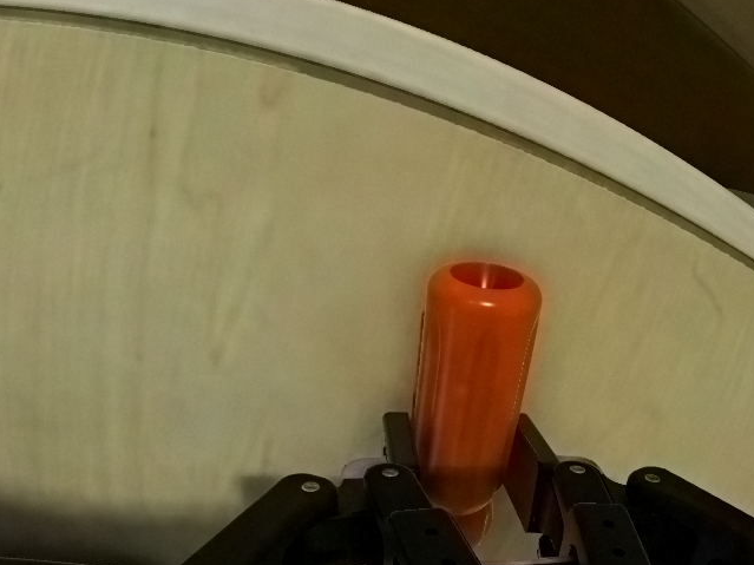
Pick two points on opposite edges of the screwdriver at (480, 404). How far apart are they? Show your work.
Actual size ≈ 2.9 cm
Opposite edges: (416, 392), (520, 413)
Size in pixels = √((520 - 416)² + (413 - 392)²) = 106 px
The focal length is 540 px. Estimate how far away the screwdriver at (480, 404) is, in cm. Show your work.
Depth = focal length × actual size / size in pixels = 540 × 2.9 / 106 = 14.8 cm
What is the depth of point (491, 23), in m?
0.299
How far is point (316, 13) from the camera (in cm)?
11.6
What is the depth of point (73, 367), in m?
0.145
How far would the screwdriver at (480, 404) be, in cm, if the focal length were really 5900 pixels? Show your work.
Depth = focal length × actual size / size in pixels = 5900 × 2.9 / 106 = 161.4 cm
